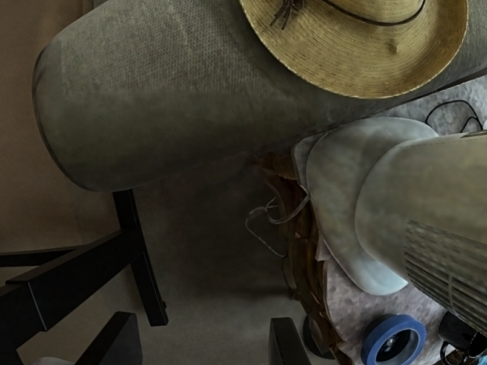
need to line the fingers up with the blue tape roll at (392, 328), which way, left or right? Answer: right
how far in front of the tool tip is the blue tape roll at (392, 328), along the approach
I need it in cm. Answer: about 23.3 centimetres
Does pixel (109, 123) lie on the left-hand or right-hand side of the gripper? Answer: left
How far the fingers are from pixel (469, 290)? I need it in cm. Answer: about 15.5 centimetres
How far does the hand have to reach forward to get level with pixel (109, 123)? I need it in cm. Answer: about 18.2 centimetres
Seen from my wrist camera, is the blue tape roll at (392, 328) above or below my line, and how far? I need it in cm. Answer: 18.5 centimetres down
